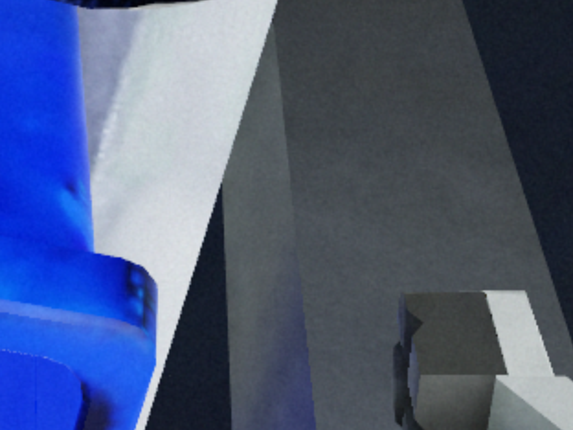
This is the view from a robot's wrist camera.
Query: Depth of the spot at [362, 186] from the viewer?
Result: 716 millimetres.
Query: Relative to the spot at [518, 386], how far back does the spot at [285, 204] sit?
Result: 564 millimetres.
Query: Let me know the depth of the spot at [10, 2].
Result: 436 millimetres.
